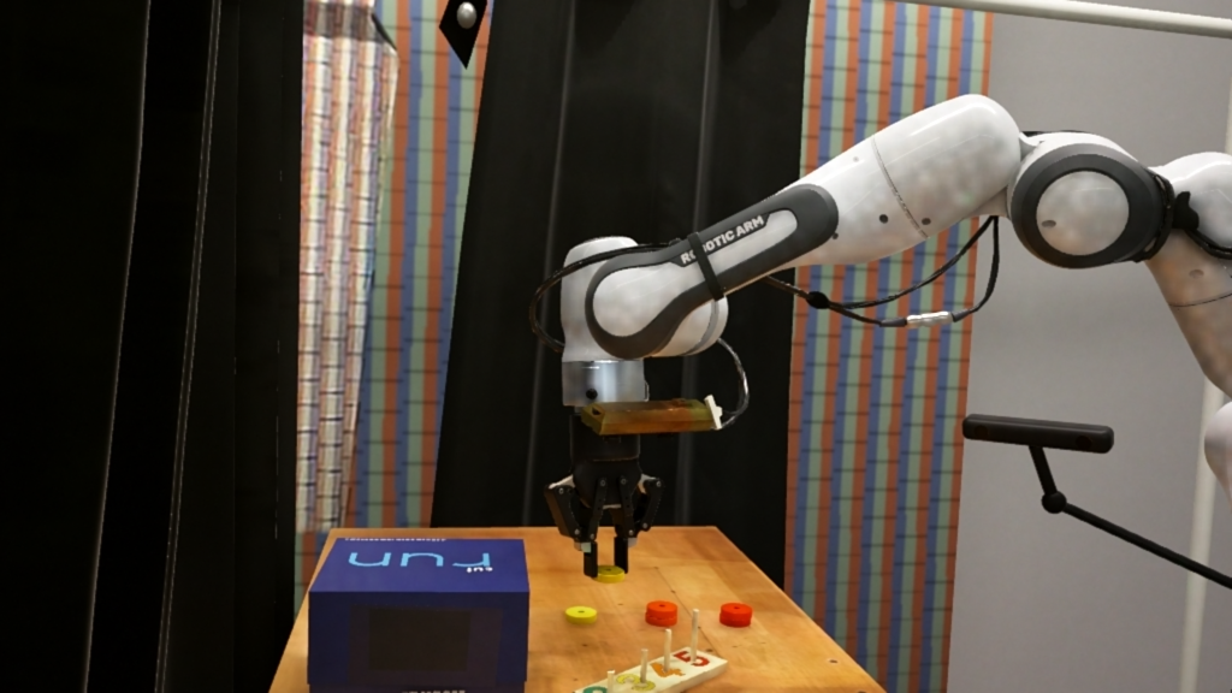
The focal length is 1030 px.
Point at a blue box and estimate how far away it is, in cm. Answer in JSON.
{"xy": [396, 632], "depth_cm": 89.6}
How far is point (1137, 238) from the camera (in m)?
0.83
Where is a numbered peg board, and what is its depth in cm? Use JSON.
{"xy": [686, 671], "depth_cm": 102.0}
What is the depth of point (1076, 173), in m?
0.82
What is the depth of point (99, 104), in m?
0.60
